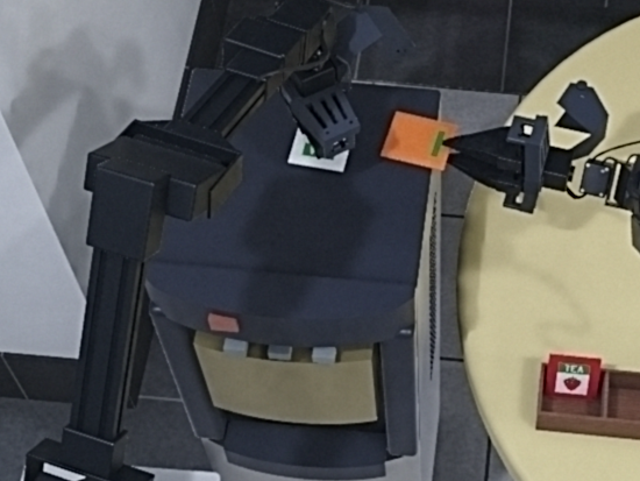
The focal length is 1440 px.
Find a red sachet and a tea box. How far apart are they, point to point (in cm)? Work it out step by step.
Red sachet: at (580, 370), depth ≈ 175.7 cm
Tea box: at (617, 400), depth ≈ 179.5 cm
Gap in the image plane ≈ 6.3 cm
Depth gap = 179.5 - 175.7 = 3.8 cm
Distance = sqrt(gap in the image plane^2 + depth gap^2) = sqrt(6.3^2 + 3.8^2) = 7.4 cm
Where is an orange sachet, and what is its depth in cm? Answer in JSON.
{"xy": [413, 142], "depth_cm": 168.0}
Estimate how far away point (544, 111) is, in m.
2.03
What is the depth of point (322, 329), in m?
1.57
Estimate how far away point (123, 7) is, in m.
2.27
